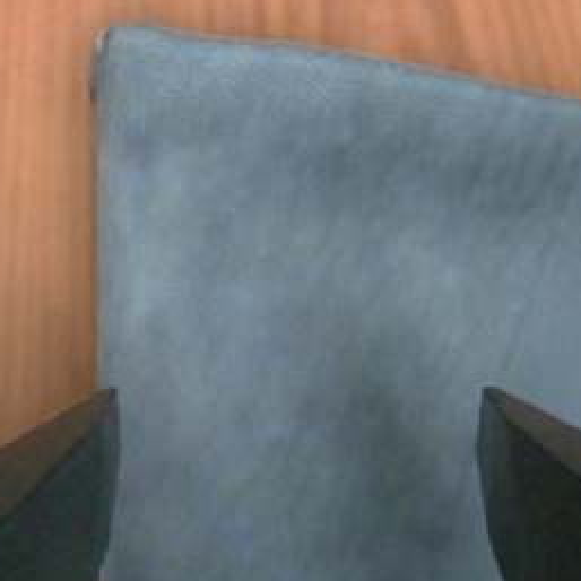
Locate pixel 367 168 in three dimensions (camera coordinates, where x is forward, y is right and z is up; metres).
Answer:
(0.216, 0.013, 0.021)

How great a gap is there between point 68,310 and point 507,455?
0.296 ft

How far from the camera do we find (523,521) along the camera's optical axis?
0.136m

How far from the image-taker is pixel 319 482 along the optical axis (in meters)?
0.206

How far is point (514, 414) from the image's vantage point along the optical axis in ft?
0.467

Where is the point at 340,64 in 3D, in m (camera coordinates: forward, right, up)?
(0.217, 0.009, 0.040)

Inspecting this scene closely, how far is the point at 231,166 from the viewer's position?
20.4 cm

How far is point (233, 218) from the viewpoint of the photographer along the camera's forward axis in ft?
0.670

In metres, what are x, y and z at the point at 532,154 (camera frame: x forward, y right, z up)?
(0.229, 0.045, 0.025)

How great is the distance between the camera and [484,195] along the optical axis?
0.742 ft

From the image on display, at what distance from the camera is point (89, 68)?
212 mm

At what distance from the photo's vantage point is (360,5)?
0.238 metres

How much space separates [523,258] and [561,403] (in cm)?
2.8

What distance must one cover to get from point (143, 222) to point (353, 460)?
0.179 feet

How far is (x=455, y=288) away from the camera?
0.224 meters
